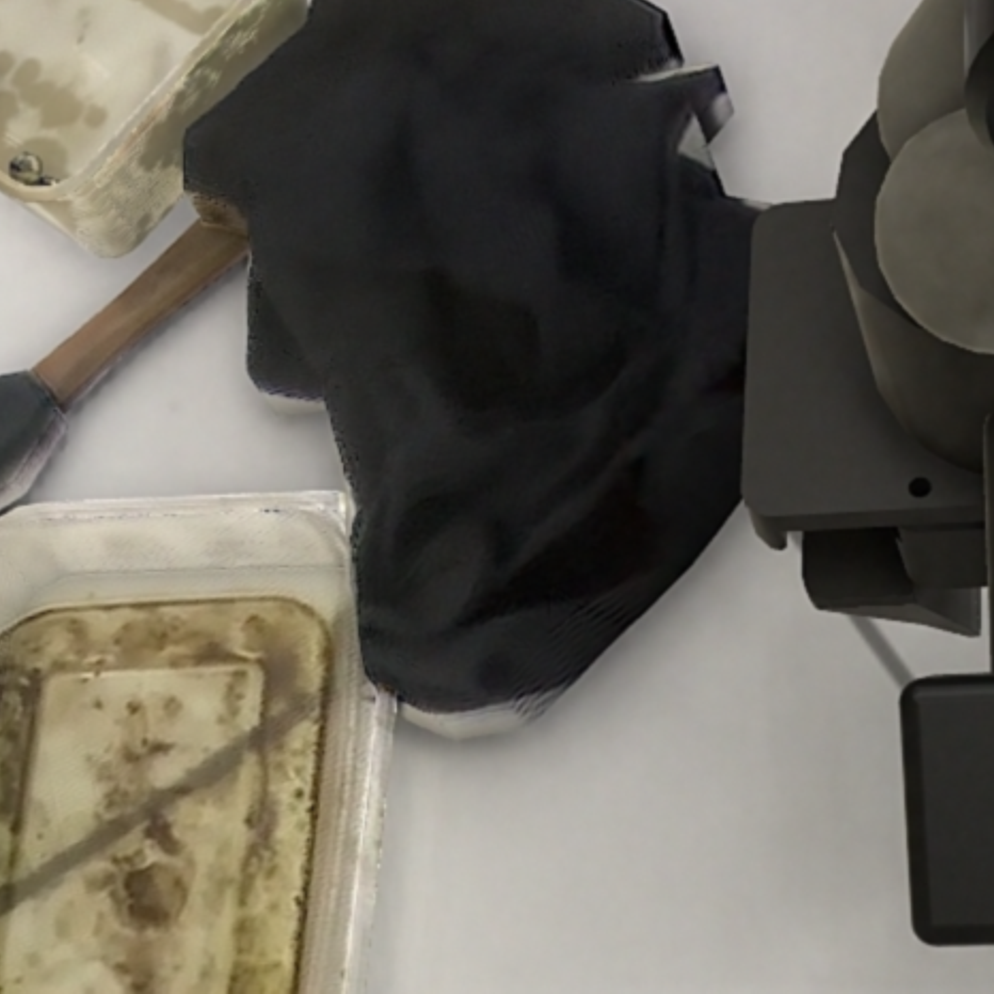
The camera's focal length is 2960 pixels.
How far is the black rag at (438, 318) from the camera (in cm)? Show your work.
Actual size ≈ 13.9 cm
Endpoints: (256, 388), (751, 200)
Size in the image = √((751 − 256)² + (388 − 200)²) = 529 px
Distance = focal length × actual size ÷ size in the image = 2960 × 13.9 ÷ 529 = 77.8 cm
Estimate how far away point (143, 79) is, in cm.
85.1
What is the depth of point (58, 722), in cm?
75.6
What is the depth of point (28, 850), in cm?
74.0
